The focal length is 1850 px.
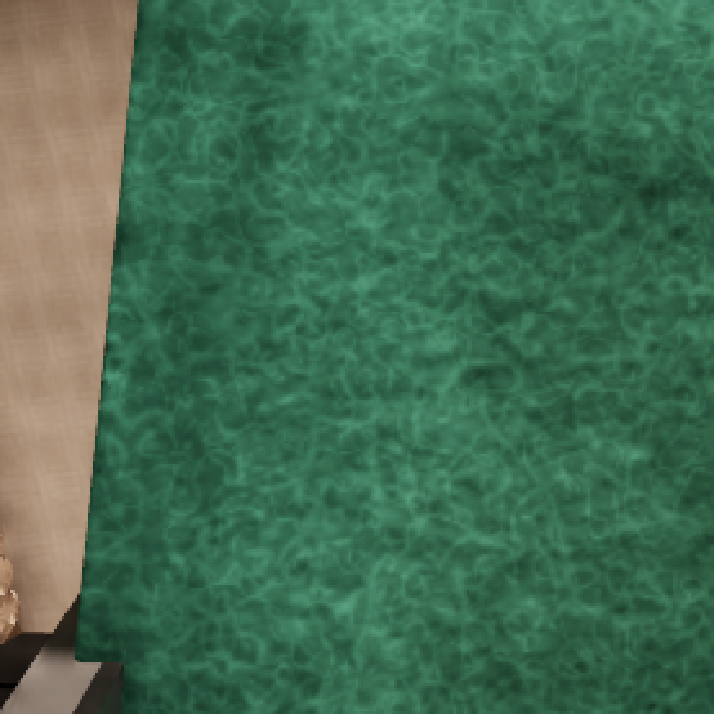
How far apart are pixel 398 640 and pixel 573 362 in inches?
0.96

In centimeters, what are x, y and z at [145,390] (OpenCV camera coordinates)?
(-1.6, 0.3, 13.9)

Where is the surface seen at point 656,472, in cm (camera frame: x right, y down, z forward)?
(2.2, 0.9, 13.5)

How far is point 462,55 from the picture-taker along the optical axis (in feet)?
0.462

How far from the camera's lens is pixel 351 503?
0.136 meters

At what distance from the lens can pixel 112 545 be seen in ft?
0.450

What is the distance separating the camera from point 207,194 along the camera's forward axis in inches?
5.54

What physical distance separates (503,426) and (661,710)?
24mm

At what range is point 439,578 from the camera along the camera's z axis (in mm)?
135

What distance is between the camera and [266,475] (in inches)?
5.40

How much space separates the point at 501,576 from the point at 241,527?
1.9 centimetres

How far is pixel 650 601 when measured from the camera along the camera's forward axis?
134 millimetres

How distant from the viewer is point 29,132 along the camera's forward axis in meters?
0.314

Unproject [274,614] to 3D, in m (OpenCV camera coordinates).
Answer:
(-0.006, 0.019, 0.136)

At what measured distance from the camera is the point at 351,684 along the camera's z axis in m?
0.134
